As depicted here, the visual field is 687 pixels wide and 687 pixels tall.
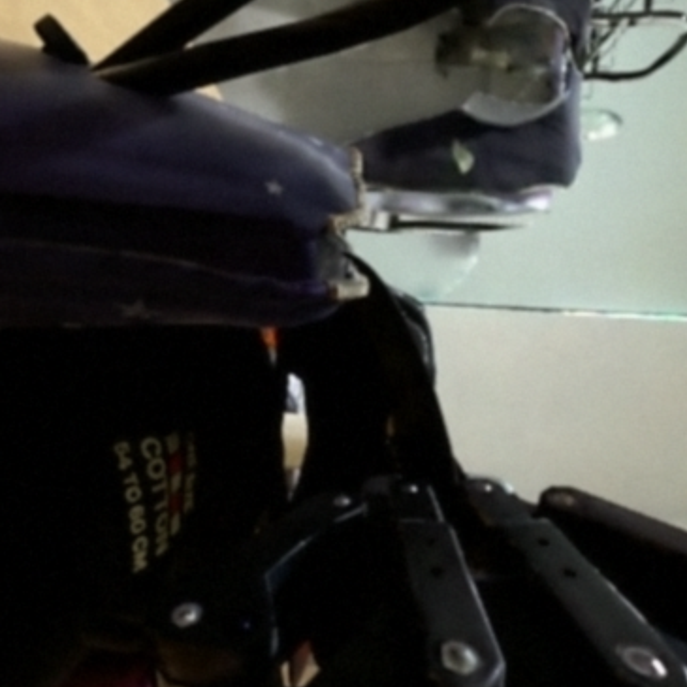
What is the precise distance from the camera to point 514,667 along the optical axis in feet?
0.22

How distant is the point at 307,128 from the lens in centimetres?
80.1

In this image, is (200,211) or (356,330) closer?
(200,211)

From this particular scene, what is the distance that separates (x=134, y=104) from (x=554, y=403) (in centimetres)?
193.4

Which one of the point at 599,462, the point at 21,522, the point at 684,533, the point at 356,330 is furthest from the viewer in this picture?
the point at 599,462

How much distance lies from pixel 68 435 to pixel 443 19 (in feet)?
3.17

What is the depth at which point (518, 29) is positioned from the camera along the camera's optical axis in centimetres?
88.0

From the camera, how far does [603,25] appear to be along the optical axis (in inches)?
45.88

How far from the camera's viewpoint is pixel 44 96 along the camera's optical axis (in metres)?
0.07

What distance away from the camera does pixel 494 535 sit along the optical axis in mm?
98

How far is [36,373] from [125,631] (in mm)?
114

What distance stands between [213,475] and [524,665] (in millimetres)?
180

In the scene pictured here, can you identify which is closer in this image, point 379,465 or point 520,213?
point 379,465

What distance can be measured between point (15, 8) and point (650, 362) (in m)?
2.06

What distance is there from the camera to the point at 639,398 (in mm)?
1784

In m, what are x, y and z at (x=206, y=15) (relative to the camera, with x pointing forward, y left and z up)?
(0.076, 0.022, 0.050)

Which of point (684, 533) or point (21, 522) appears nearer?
point (684, 533)

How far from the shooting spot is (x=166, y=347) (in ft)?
0.65

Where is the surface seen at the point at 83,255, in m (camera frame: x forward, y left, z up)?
(0.066, 0.038, 0.012)

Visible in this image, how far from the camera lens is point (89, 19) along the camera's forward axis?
21.3 cm

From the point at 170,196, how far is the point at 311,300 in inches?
1.01

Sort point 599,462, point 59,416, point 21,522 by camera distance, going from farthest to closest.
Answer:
point 599,462
point 59,416
point 21,522

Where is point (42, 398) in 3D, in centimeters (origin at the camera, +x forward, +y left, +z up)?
(14.9, 10.3, -2.0)
